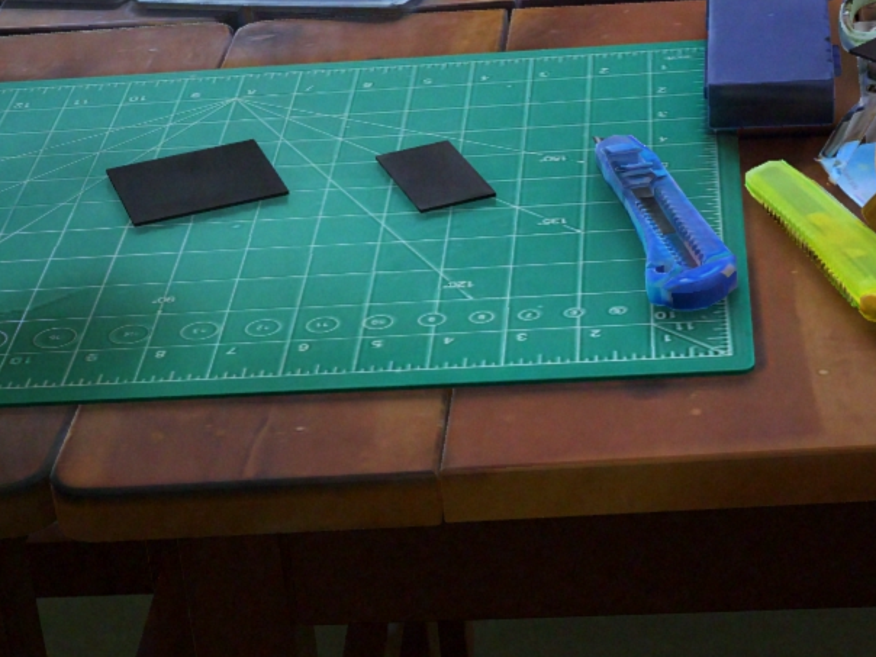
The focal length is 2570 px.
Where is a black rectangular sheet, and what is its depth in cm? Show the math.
Position in the image: (226, 168)
Endpoints: (118, 198), (272, 166)
Apparent size = √((272 - 118)² + (198 - 166)²) = 157 px
Physical size ≈ 6.3 cm
Depth = focal length × physical size / apparent size = 2570 × 6.3 / 157 = 103.1 cm
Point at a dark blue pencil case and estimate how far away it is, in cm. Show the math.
Position in the image: (753, 0)
Endpoints: (707, 44), (837, 44)
Apparent size = 837 - 707 = 130 px
Physical size ≈ 5.3 cm
Depth = focal length × physical size / apparent size = 2570 × 5.3 / 130 = 104.8 cm
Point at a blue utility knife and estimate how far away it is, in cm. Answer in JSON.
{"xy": [659, 219], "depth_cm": 94.5}
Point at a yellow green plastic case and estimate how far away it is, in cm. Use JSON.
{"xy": [833, 253], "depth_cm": 90.5}
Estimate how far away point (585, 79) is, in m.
1.089
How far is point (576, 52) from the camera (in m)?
1.116
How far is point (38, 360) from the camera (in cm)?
91.0
